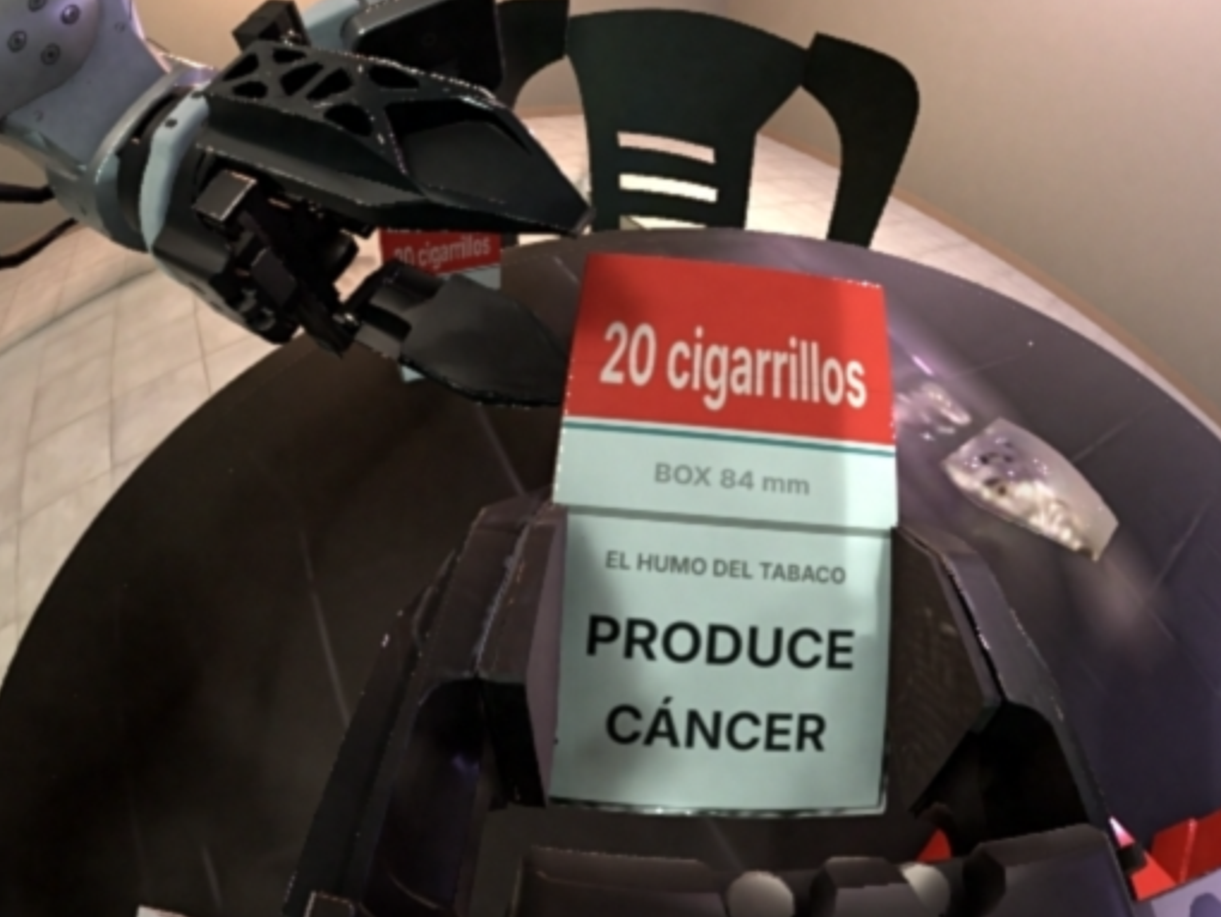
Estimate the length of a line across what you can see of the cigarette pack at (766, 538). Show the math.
Real span ≈ 5.0 cm
Edge pixels: (567, 532), (890, 542)
Apparent span = √((890 - 567)² + (542 - 532)²) = 323 px
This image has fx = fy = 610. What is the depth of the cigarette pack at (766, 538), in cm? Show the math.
Depth = focal length · real span / apparent span = 610 · 5.0 / 323 = 9.4 cm
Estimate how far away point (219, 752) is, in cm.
15.5
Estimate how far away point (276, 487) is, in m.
0.233
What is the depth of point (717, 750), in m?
0.082
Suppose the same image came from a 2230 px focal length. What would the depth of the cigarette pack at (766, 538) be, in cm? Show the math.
Depth = focal length · real span / apparent span = 2230 · 5.0 / 323 = 34.5 cm
